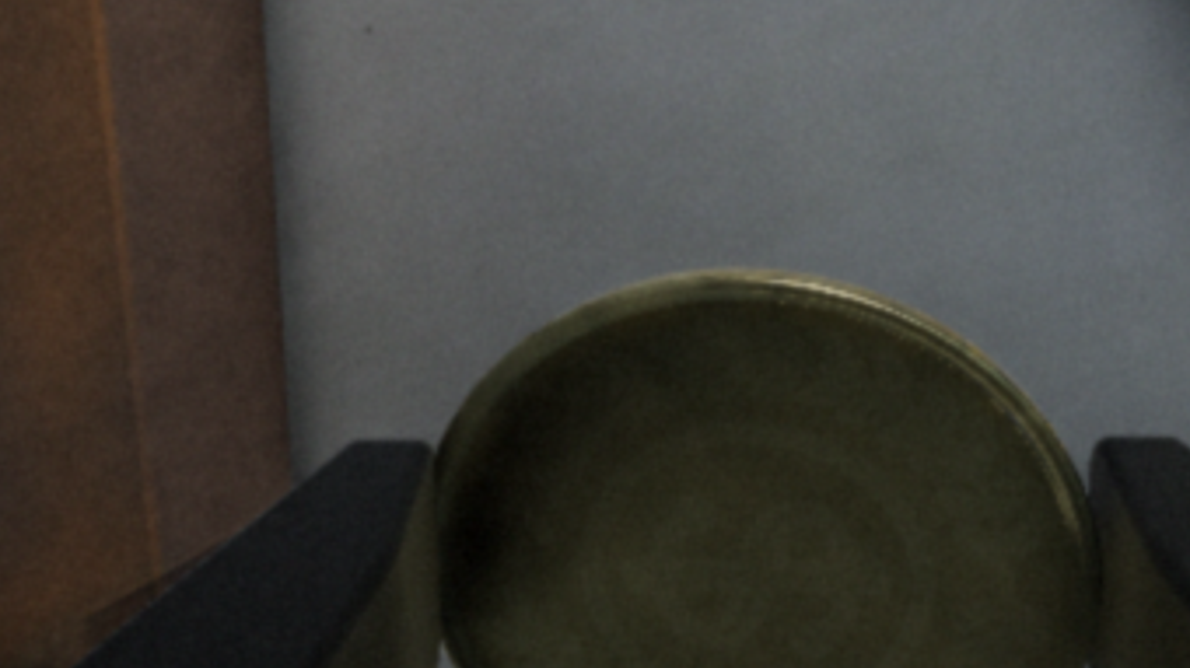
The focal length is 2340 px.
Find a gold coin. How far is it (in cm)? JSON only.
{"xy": [691, 599], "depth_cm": 11.7}
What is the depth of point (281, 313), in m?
0.363
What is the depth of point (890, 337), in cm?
10.9
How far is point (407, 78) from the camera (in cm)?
31.6
